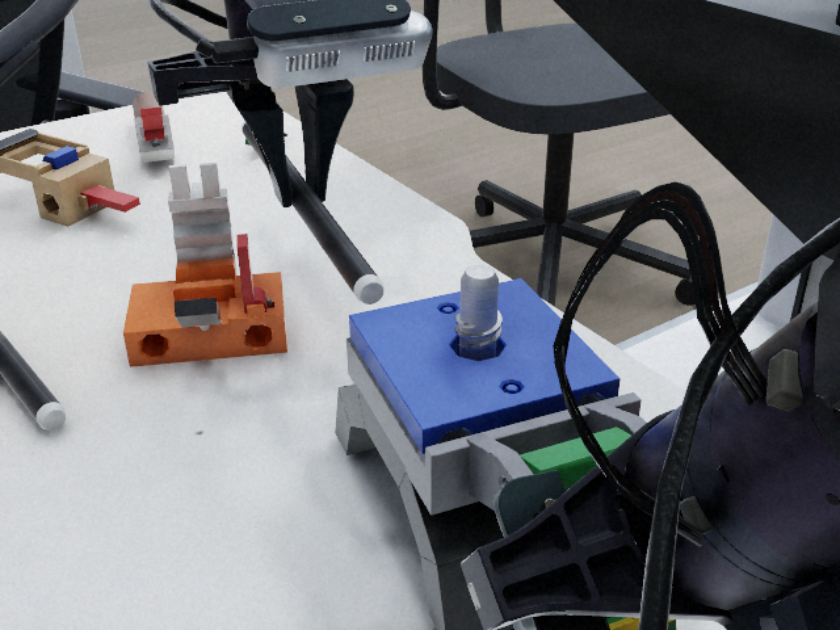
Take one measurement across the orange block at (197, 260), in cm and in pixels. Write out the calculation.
Physical span: about 10.8 cm
Edges: (191, 187), (207, 359)
Span in the image = sqrt((207 - 191)^2 + (359 - 187)^2) = 173 px
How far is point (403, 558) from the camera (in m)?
0.438
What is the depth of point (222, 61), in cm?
44.0
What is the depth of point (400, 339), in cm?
42.3
